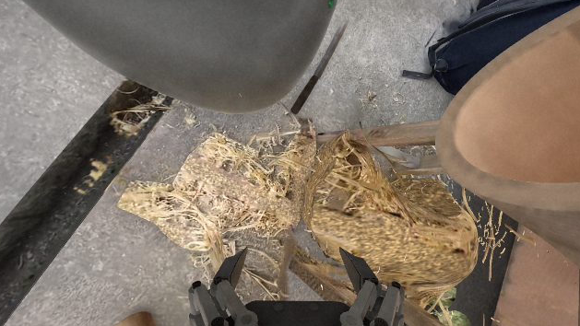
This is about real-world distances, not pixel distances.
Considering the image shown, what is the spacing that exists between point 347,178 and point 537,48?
1.109ft

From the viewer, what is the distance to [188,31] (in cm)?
26.0

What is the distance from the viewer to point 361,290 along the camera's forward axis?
0.372ft

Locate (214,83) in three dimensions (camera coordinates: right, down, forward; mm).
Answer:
(-127, -135, 310)

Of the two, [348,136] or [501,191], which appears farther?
[348,136]

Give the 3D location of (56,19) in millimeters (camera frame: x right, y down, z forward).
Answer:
(-331, -204, 259)

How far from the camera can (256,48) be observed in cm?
29.0

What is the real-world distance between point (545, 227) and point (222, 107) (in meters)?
0.427

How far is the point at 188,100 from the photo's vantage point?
0.388 meters

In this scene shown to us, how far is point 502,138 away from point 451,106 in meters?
0.031

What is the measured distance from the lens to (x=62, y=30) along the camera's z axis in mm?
282

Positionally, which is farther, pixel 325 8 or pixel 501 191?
pixel 325 8

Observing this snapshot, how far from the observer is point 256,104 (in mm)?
402

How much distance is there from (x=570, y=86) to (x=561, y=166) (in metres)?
0.050

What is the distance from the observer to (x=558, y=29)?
70mm

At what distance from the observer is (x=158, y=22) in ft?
0.825

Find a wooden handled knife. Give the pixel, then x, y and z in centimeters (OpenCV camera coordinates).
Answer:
[298,101], at (2.3, -18.4, 55.1)
